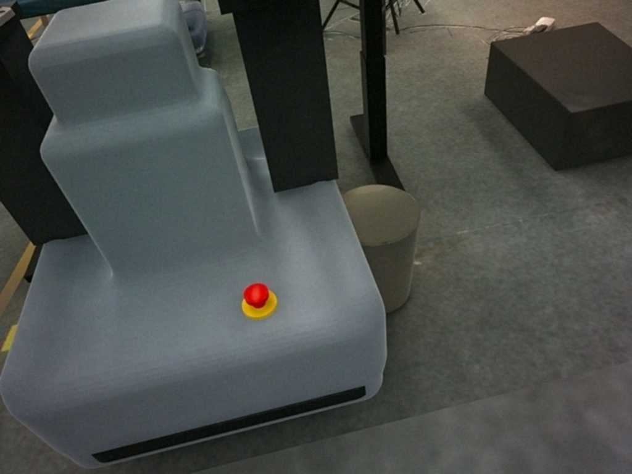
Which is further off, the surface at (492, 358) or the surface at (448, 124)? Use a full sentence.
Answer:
As for the surface at (492, 358) and the surface at (448, 124), the farther away is the surface at (448, 124).
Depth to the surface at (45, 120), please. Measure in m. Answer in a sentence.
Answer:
The distance between the camera and the surface at (45, 120) comes out to 0.82 m.
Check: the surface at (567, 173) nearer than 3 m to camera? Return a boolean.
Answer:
True
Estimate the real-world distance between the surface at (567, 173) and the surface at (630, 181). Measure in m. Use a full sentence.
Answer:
The distance separating the surface at (567, 173) and the surface at (630, 181) is roughly 0.17 m.
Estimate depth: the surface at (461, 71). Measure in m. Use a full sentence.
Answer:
The photo places the surface at (461, 71) at a depth of 2.09 m.
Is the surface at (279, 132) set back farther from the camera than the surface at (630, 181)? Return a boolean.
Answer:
False
